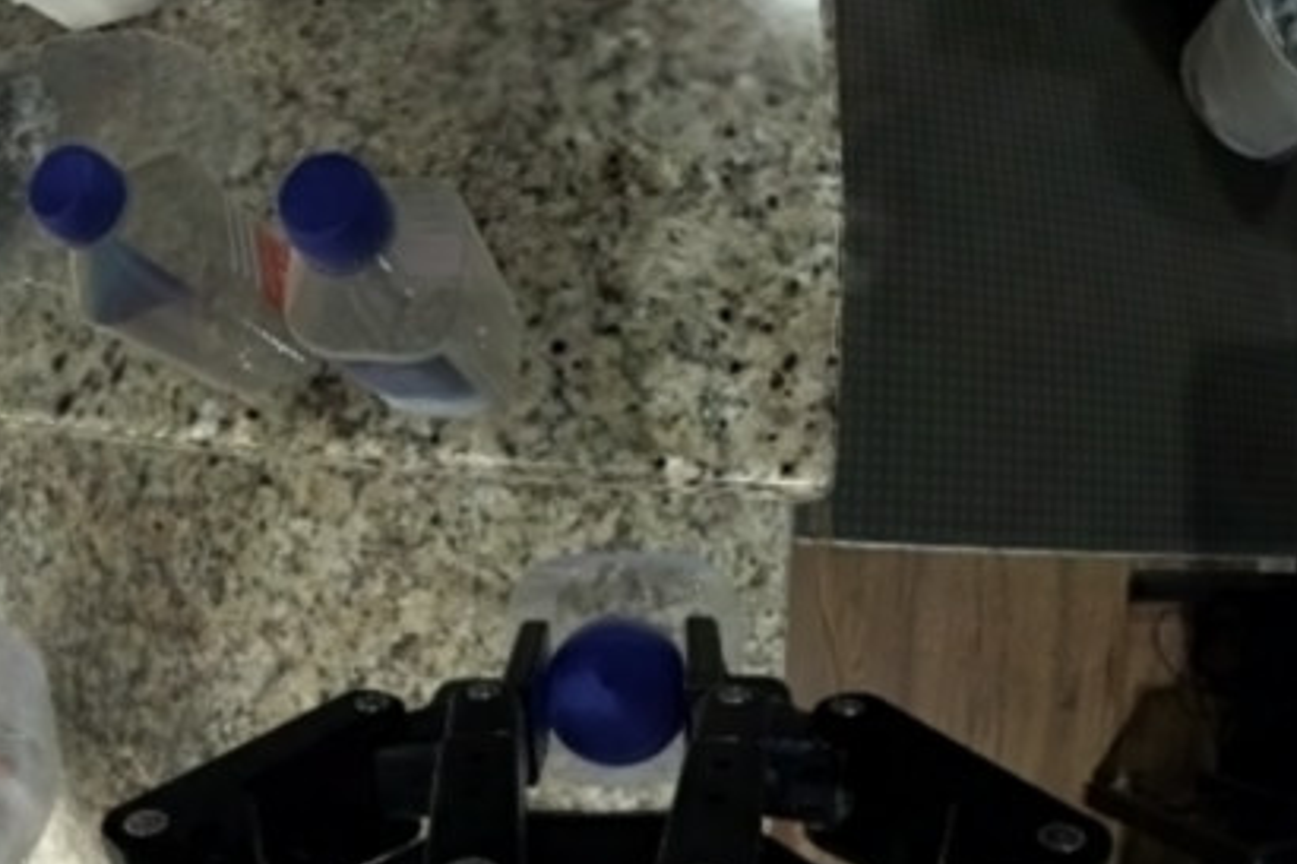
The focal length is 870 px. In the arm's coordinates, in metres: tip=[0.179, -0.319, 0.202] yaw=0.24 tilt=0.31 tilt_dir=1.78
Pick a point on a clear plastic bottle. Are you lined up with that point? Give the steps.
Clear plastic bottle: at (204, 314)
Going straight down, the gripper lands at: (633, 622)
Gap right in the picture ≈ -0.159 m
Gap up in the picture ≈ 0.109 m
Picture right, in the arm's axes = (cos(yaw), sin(yaw)) = (cos(0.24), sin(0.24)) = (0.971, 0.238)
Picture up, in the arm's axes = (-sin(yaw), cos(yaw)) = (-0.238, 0.971)
Move = gap right * picture right + gap up * picture up = -0.159 * (0.971, 0.238) + 0.109 * (-0.238, 0.971) = (-0.180, 0.068) m
Goal = tip + move = (0.179, -0.319) + (-0.180, 0.068) = (-0.001, -0.251) m
Length of the move = sqrt((-0.180)^2 + 0.068^2) = 0.192 m
Lined up (within 0.02 m)? 0.192 >= 0.02, so no
